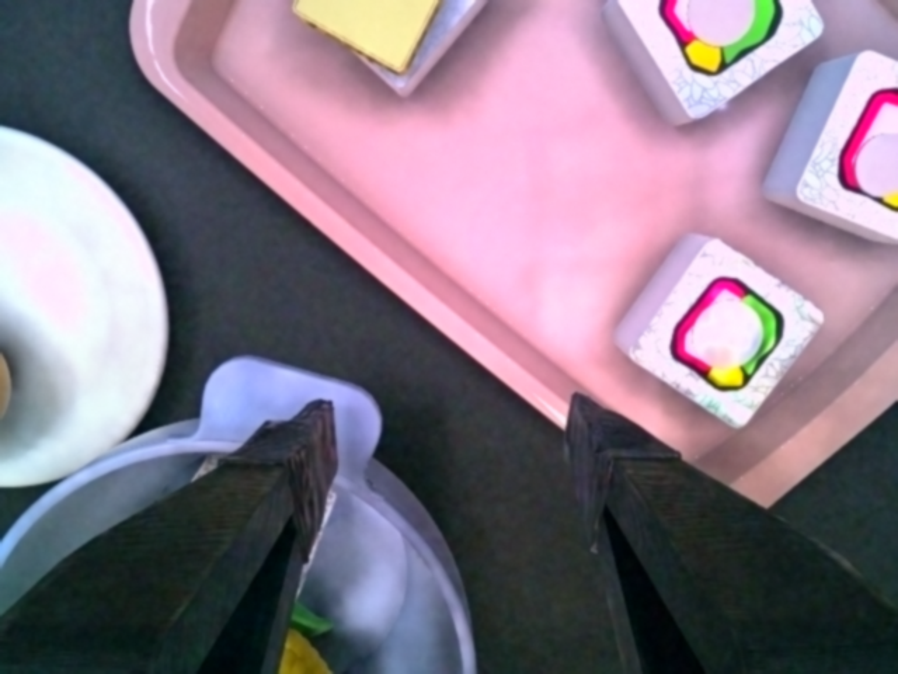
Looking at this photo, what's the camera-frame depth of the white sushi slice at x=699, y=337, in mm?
193
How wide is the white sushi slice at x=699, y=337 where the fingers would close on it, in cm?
4.1
